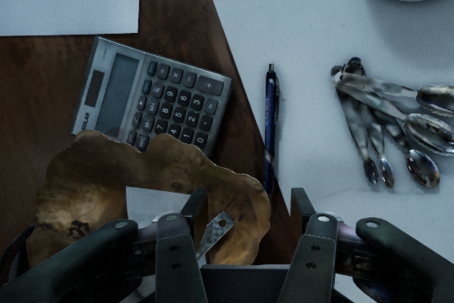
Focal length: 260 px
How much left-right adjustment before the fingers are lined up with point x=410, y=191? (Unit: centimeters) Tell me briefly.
15.0 centimeters right.
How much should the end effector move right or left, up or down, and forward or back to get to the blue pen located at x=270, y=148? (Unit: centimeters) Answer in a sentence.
Go 1.8 centimeters right, 1.4 centimeters up and 9.3 centimeters forward.
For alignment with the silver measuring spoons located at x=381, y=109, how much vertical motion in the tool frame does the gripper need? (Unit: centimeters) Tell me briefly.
5.1 centimeters up relative to the gripper axis.
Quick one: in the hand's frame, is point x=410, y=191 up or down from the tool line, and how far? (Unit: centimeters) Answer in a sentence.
For the arm to point straight at point x=410, y=191, its up/down shift in the tool frame is 2.4 centimeters down.
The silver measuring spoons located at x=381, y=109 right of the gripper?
yes
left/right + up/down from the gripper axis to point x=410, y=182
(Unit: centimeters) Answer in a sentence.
Aligning the claw with point x=410, y=182 in the tool frame takes 15.0 centimeters right and 1.6 centimeters down.
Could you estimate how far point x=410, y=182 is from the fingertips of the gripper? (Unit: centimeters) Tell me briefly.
approx 17.2 centimeters
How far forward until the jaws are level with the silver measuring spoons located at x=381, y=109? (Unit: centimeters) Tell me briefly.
8.8 centimeters forward.
